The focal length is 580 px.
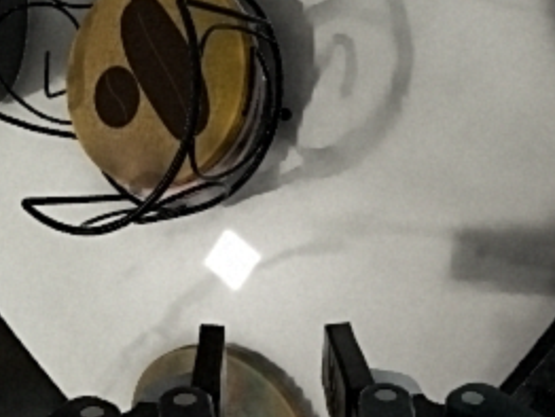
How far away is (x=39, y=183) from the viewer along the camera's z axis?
320 millimetres

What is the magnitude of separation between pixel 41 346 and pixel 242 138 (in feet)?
0.632

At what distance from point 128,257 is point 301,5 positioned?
15.4 cm

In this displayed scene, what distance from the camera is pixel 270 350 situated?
265mm

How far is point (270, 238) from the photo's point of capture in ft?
0.855

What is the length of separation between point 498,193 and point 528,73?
4.8cm

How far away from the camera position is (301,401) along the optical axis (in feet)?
0.854

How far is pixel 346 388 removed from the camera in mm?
135

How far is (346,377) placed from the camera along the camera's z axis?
0.456ft

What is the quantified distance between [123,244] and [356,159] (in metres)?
0.131

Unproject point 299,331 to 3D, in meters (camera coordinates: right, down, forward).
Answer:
(0.010, 0.055, 0.258)

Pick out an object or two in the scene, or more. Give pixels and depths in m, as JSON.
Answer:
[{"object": "black looping wire", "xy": [267, 138], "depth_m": 0.244}]

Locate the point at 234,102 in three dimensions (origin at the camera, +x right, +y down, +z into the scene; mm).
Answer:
(-17, -42, 228)

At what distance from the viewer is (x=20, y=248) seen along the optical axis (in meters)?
0.331

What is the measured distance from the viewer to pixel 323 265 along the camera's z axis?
251 millimetres
